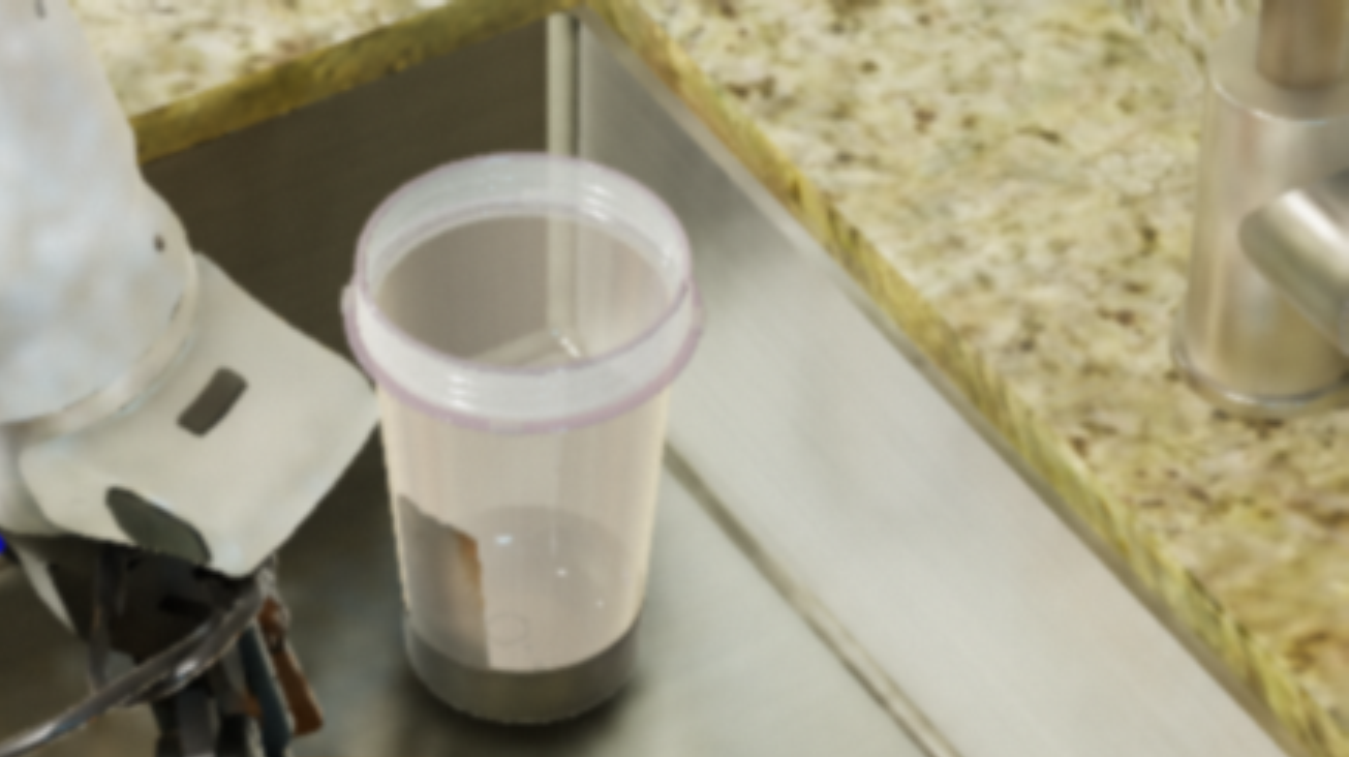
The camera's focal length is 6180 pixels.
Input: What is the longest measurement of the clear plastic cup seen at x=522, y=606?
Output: Approximately 0.6 feet
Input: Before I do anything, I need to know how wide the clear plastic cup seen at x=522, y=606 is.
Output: Approximately 0.3 feet
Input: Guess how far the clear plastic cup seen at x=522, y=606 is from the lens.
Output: Approximately 6.0 feet
